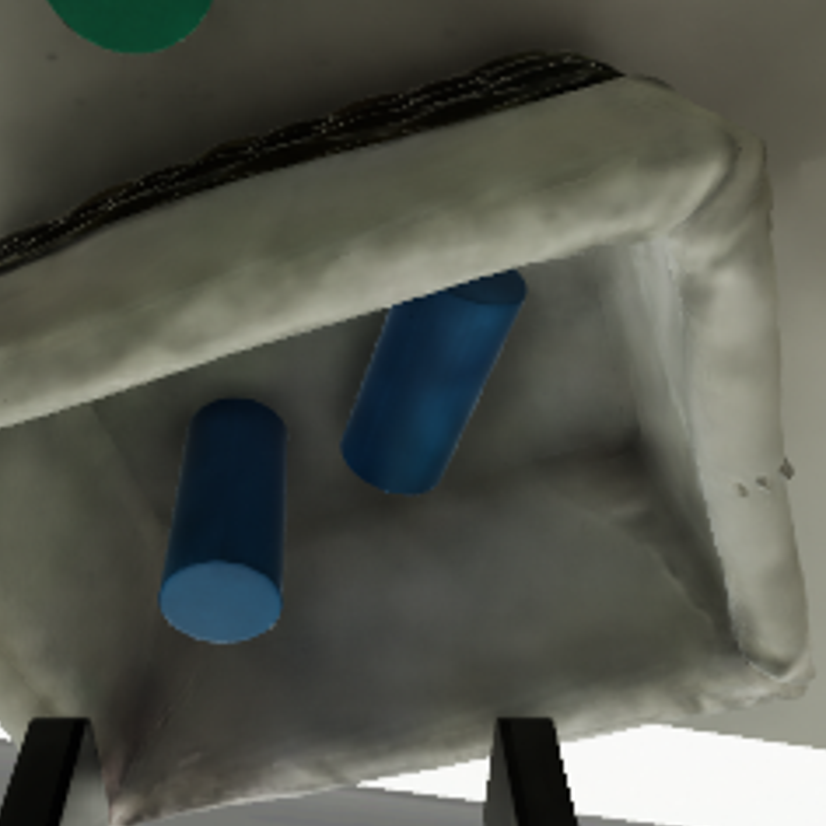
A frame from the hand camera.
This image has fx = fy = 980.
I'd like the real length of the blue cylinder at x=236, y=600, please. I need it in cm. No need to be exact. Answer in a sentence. That's around 6 cm.
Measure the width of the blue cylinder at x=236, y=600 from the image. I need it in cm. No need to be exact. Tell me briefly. 3 cm, roughly.
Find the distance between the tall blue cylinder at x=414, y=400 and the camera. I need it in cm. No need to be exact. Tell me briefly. 23 cm, roughly.
